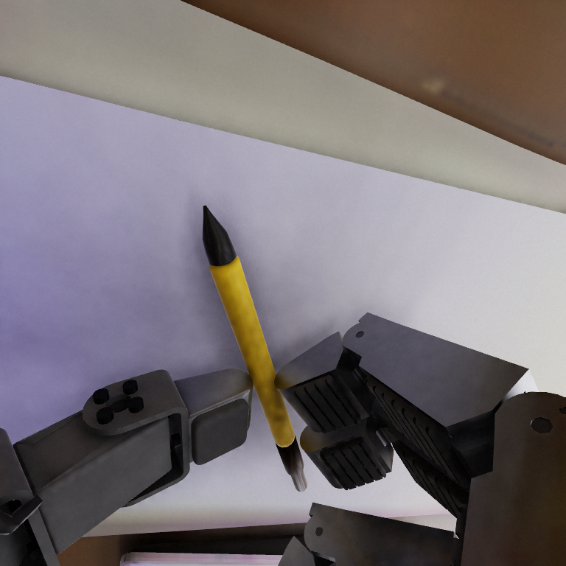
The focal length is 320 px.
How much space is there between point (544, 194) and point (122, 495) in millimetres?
166

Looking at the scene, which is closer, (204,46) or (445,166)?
(204,46)

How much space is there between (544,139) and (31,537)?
19.3 centimetres

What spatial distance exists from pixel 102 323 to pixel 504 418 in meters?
0.114

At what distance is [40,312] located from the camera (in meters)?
0.102

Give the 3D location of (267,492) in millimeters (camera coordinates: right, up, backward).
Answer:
(-8, -115, -173)

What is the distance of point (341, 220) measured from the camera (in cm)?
10.3

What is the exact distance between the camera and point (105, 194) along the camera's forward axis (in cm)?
8.8

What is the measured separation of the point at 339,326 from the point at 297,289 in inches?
1.00

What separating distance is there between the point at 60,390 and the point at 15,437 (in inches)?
1.29

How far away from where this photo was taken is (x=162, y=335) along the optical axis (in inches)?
4.47

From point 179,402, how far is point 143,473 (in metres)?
0.023

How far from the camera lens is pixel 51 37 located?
0.073 meters

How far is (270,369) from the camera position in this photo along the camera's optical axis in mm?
106

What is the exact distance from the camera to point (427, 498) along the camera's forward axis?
20.4cm

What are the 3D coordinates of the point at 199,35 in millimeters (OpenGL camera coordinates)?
(-20, 61, -77)

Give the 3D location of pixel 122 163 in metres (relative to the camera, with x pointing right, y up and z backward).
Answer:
(-0.043, 0.032, -0.085)

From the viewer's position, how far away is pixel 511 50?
3.60 inches

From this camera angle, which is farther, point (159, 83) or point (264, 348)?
point (264, 348)

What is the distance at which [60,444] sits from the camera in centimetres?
7.8
